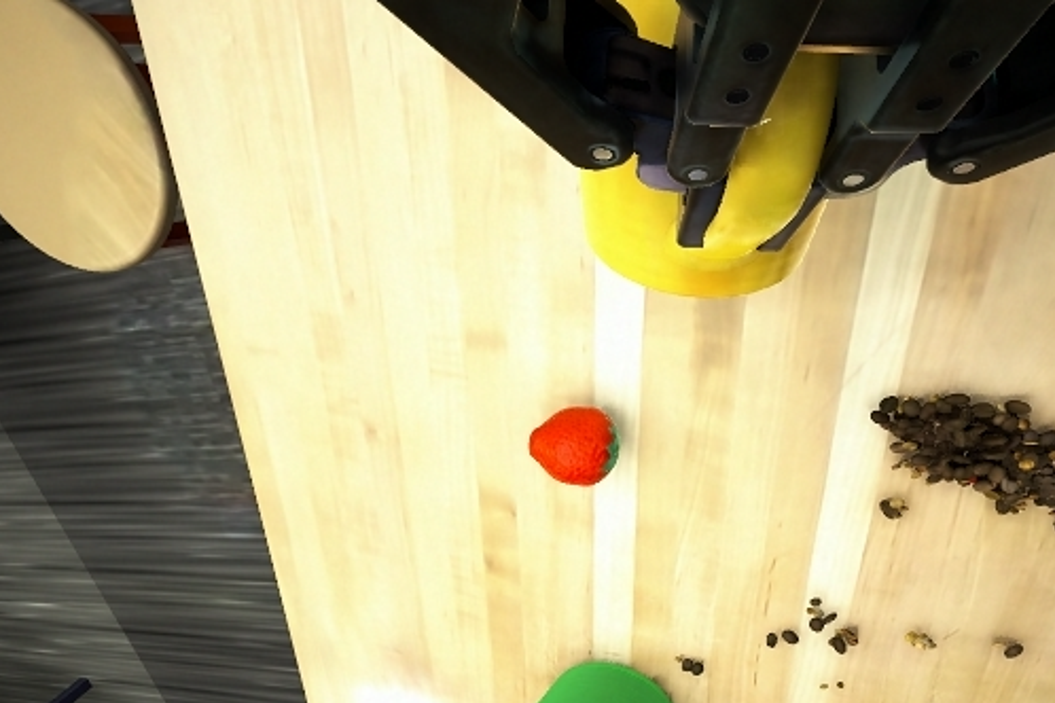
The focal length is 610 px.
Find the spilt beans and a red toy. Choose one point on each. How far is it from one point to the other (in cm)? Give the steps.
Spilt beans: pixel (964, 420), depth: about 29.3 cm
Red toy: pixel (573, 449), depth: about 31.8 cm
Gap across the image: about 19.0 cm
Depth gap = 31.8 - 29.3 = 2.5 cm
Distance = sqrt(gap across the image^2 + depth gap^2) = sqrt(19.0^2 + 2.5^2) = 19.2 cm
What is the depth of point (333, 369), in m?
0.39
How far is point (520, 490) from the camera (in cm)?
39.0
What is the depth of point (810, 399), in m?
0.32
